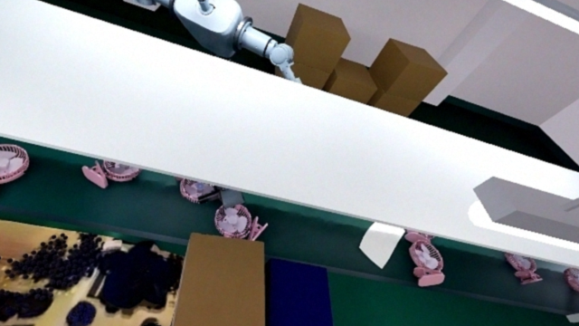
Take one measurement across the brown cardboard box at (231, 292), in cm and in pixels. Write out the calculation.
Actual size ≈ 25.1 cm
Edges: (178, 291), (264, 294)
Size in the image = √((264 − 178)² + (294 − 291)²) = 86 px
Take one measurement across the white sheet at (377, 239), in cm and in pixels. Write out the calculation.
Actual size ≈ 16.8 cm
Edges: (365, 233), (394, 249)
Size in the image = √((394 − 365)² + (249 − 233)²) = 33 px
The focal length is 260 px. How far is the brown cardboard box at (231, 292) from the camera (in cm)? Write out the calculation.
Depth = focal length × actual size / size in the image = 260 × 25.1 / 86 = 75.9 cm
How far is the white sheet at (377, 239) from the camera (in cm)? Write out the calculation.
Depth = focal length × actual size / size in the image = 260 × 16.8 / 33 = 132.4 cm
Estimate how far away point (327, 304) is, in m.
0.87
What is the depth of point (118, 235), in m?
1.00
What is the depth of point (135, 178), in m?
1.17
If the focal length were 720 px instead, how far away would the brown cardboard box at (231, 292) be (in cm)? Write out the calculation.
Depth = focal length × actual size / size in the image = 720 × 25.1 / 86 = 210.1 cm
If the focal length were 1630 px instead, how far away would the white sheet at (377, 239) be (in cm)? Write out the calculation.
Depth = focal length × actual size / size in the image = 1630 × 16.8 / 33 = 829.8 cm
